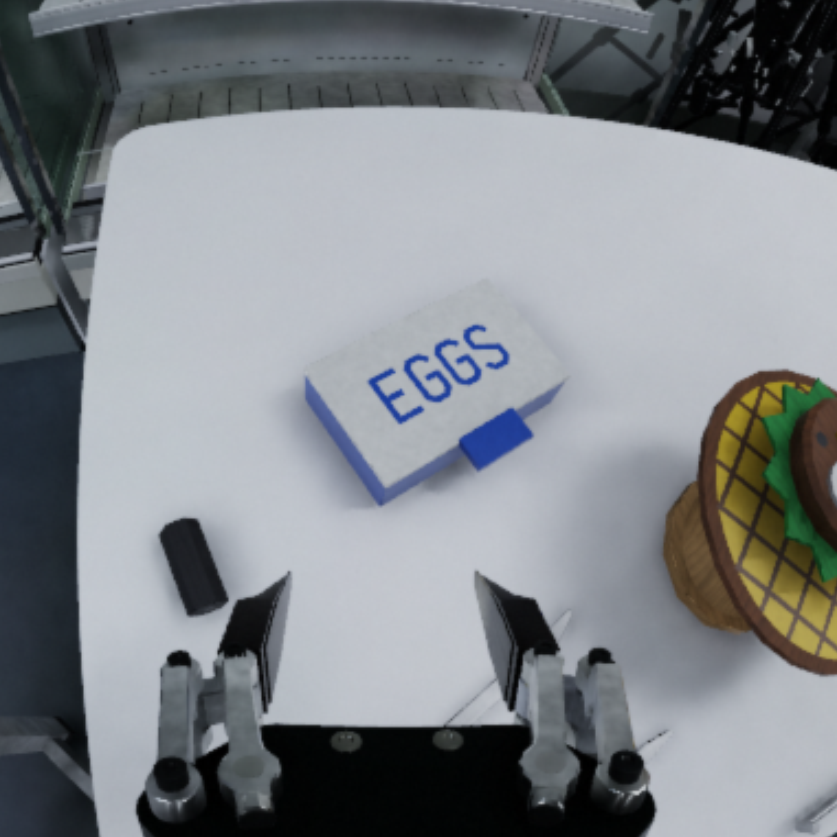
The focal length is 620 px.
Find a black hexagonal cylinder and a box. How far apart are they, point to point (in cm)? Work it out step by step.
Black hexagonal cylinder: pixel (203, 583), depth ≈ 29.1 cm
Box: pixel (440, 356), depth ≈ 32.5 cm
Gap across the image ≈ 16.5 cm
Depth gap = 32.5 - 29.1 = 3.4 cm
Distance = √(gap across the image² + depth gap²) = √(16.5² + 3.4²) = 16.8 cm
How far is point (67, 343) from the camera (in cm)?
111.9
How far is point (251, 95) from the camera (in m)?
1.04
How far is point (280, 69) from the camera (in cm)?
106.5
